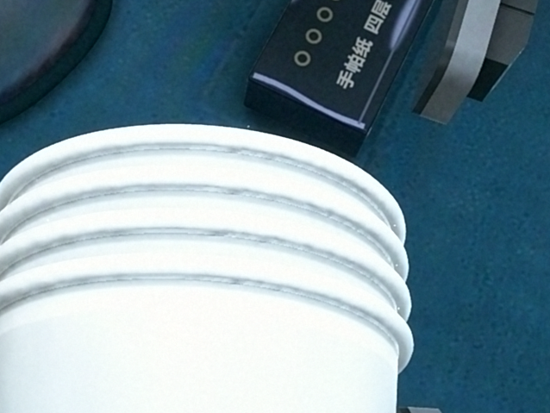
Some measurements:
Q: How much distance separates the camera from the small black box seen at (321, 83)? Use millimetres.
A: 359
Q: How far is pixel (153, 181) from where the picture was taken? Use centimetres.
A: 12.6
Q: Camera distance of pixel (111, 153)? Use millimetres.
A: 132
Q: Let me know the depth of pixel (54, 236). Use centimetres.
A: 12.6
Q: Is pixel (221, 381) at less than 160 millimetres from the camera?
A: Yes
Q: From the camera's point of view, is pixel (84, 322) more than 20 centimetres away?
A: No
